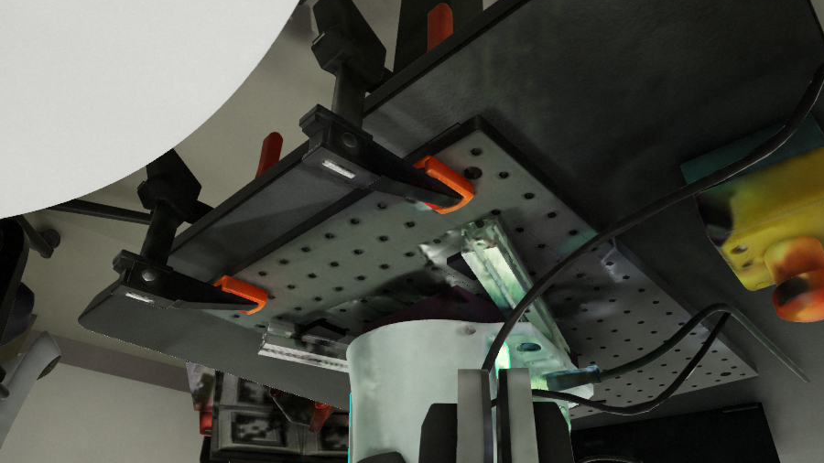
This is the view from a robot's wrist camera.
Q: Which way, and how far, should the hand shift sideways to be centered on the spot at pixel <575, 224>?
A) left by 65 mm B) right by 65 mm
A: B)
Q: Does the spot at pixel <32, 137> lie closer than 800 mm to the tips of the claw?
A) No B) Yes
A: B)
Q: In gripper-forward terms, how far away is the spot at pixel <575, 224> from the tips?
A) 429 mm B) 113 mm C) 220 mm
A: C)
